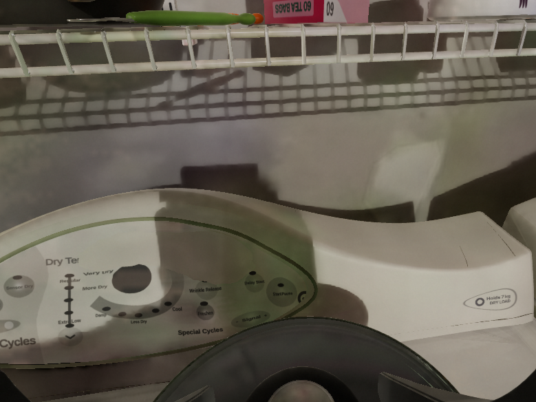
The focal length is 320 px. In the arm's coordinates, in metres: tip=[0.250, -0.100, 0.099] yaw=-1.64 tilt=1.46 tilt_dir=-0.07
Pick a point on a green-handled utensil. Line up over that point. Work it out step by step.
Green-handled utensil: at (179, 20)
Going straight down, the gripper lands at: (298, 399)
Offset right in the picture: about -0.073 m
Offset up in the picture: about 0.180 m
Picture right, in the arm's axes = (cos(yaw), sin(yaw)) = (cos(-1.64), sin(-1.64)) = (-0.069, -0.998)
Picture up, in the arm's axes = (-sin(yaw), cos(yaw)) = (0.998, -0.069)
Move = offset right * picture right + offset up * picture up = -0.073 * (-0.069, -0.998) + 0.180 * (0.998, -0.069) = (0.185, 0.060) m
New position = tip + move = (0.250, -0.100) + (0.185, 0.060) = (0.435, -0.040) m
Distance to move = sqrt(0.185^2 + 0.060^2) = 0.194 m
Lined up before the move (within 0.02 m)? 0.194 >= 0.02, so no
